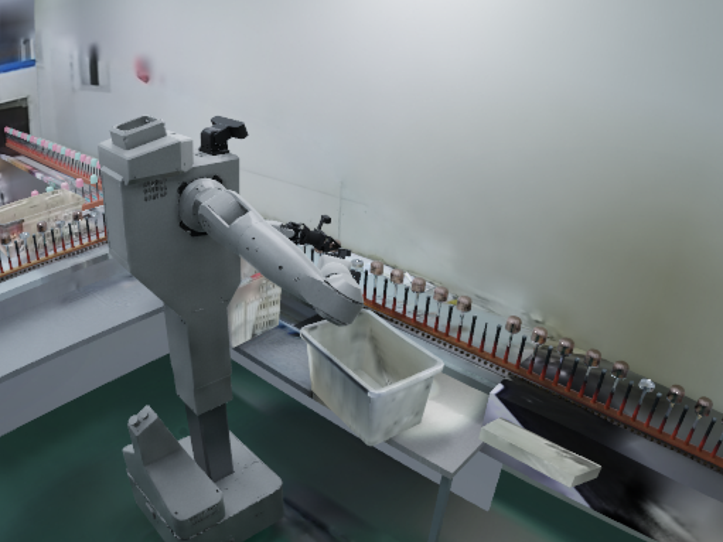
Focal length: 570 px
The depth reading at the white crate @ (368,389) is 1.69 metres.
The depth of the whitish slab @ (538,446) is 1.63 metres.
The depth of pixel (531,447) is 1.63 metres.
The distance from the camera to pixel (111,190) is 1.50 metres.
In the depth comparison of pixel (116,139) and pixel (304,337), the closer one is pixel (116,139).
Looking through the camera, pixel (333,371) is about 1.88 metres away.
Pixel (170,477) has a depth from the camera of 1.85 metres.
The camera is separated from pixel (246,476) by 2.14 metres.
